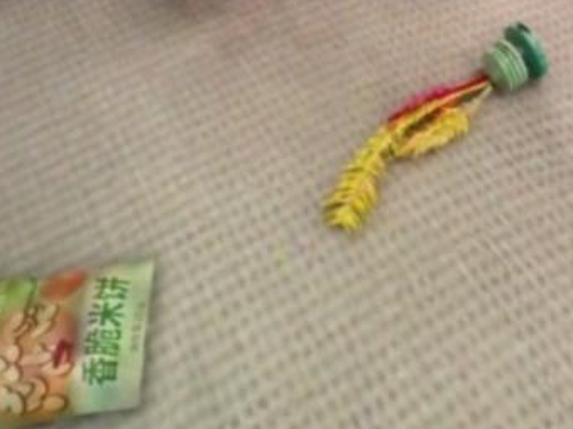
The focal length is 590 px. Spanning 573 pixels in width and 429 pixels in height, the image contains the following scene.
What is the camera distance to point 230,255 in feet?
1.25

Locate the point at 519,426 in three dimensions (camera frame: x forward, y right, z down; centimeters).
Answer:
(30.0, 12.4, 11.3)

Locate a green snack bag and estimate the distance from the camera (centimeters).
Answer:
(93,362), 33.7 centimeters

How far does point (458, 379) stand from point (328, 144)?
7.09 inches

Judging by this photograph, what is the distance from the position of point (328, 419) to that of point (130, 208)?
0.19m

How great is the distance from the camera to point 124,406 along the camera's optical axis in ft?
1.10

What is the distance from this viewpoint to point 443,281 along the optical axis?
348 millimetres

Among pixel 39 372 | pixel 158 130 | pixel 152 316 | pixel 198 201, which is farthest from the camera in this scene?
pixel 158 130

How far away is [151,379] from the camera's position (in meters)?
0.35

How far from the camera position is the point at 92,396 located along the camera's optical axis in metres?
0.33

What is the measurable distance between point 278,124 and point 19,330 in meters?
0.20

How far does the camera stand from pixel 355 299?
35.1 cm

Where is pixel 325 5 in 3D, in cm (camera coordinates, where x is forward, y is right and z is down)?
(48.0, 3.3, -16.8)

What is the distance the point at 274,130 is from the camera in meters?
0.42

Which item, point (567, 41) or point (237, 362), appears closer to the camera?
point (237, 362)

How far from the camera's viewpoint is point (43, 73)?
1.582ft

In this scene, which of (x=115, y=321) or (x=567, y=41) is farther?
(x=567, y=41)

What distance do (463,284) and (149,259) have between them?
18.9 cm
